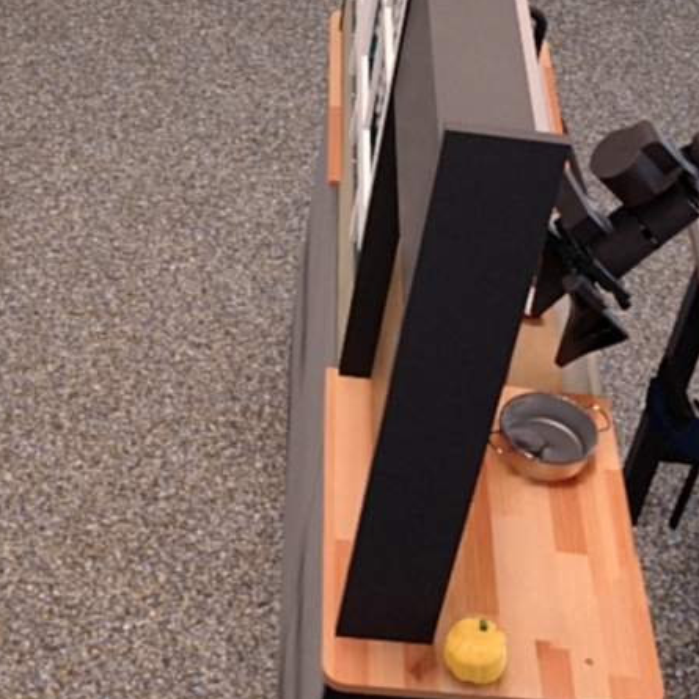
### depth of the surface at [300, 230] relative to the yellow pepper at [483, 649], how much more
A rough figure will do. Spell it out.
One hundred thirty-two centimetres

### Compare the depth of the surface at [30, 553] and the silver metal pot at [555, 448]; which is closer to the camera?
The silver metal pot at [555, 448]

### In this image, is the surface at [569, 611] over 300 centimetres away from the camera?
Nope

